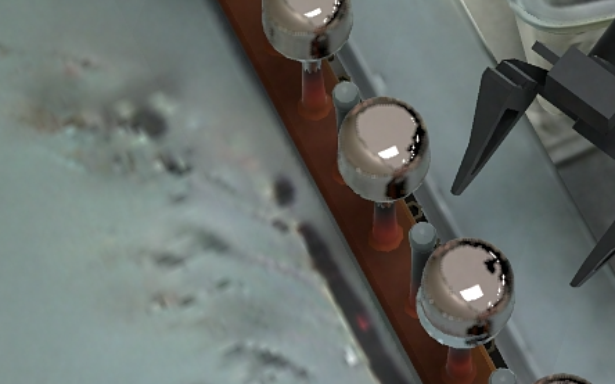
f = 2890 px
Prompt: What is the Euclidean distance between the spot at pixel (356, 223) and the shiny copper cap at pixel (460, 289)? I need it in metres.
Response: 0.22 m

Prompt: Give me the depth of the spot at pixel (605, 108). I need it in metres.
Response: 1.54 m

Prompt: What is the distance between the camera and the shiny copper cap at pixel (460, 289)? I need it in metres.
Response: 1.65 m

Prompt: Can you estimate how far the spot at pixel (394, 135) is from the spot at pixel (605, 108)? I need it in metres.
Response: 0.17 m

Prompt: What's the camera depth reading for the spot at pixel (373, 196)? I need it in metres.
Response: 1.71 m

Prompt: Find the depth of the spot at pixel (301, 117). I need it in metres.
Response: 1.89 m

Prompt: How far is the spot at pixel (302, 40) away from the spot at pixel (301, 117)? I need it in metres.
Response: 0.17 m

